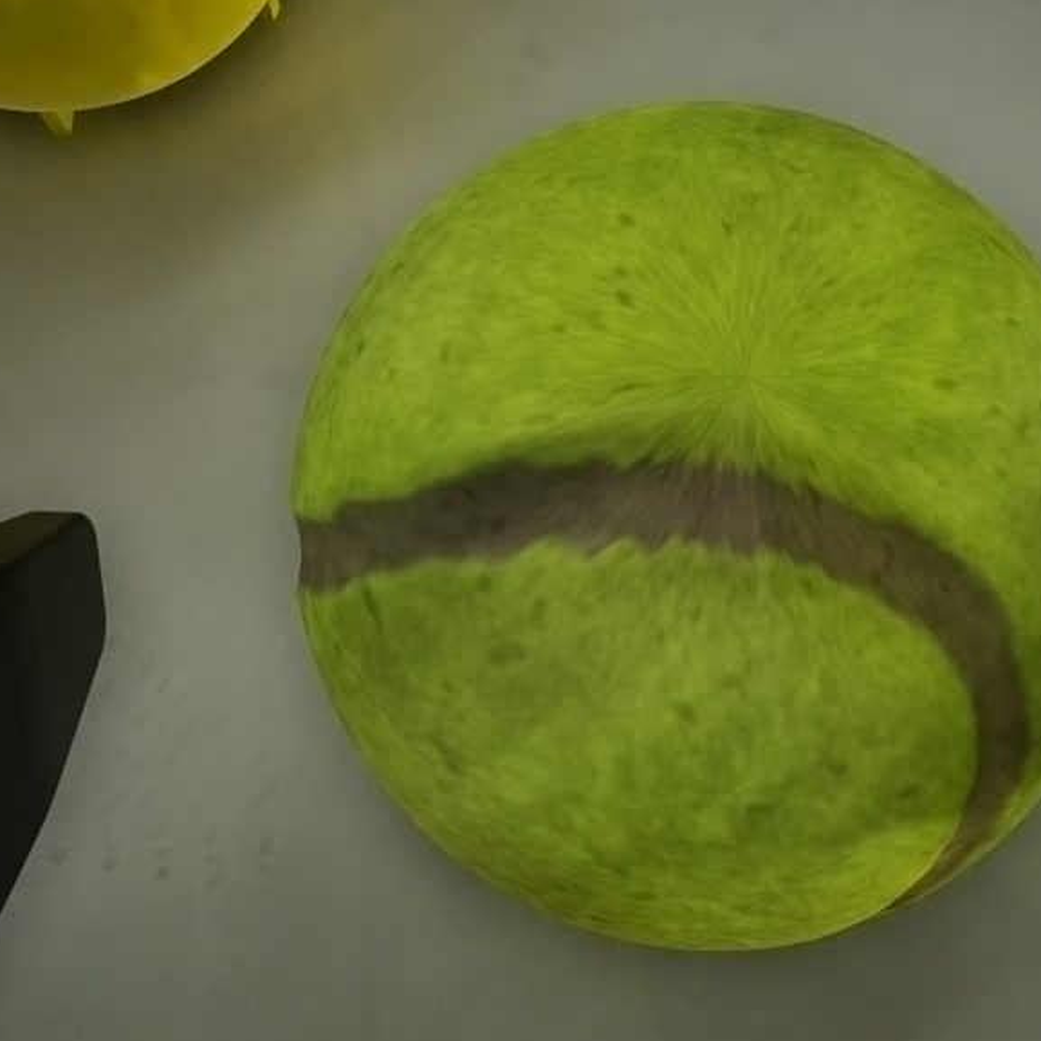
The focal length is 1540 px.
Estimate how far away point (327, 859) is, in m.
0.143
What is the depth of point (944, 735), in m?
0.094
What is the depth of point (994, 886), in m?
0.143
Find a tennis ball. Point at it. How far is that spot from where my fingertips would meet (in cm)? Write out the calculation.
Where the fingertips would meet: pixel (702, 598), depth ≈ 11.3 cm
Tennis ball: pixel (843, 527), depth ≈ 8.9 cm
Ahead = object depth - fingertip depth = 8.9 - 11.3 = -2.4 cm
Right of the fingertips ≈ 0.7 cm
Down from the fingertips ≈ -0.6 cm
Total distance = √(ahead² + right² + down²) = √((-2.4)² + 0.7² + (-0.6)²) = 2.6 cm
